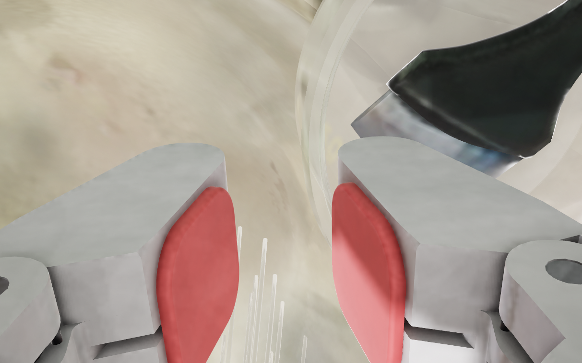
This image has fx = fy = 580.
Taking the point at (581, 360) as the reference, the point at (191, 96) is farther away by 34.0 cm.
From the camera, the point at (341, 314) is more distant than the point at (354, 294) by 31.7 cm.
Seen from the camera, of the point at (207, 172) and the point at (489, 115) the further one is the point at (489, 115).
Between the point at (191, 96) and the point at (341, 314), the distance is 19.2 cm.
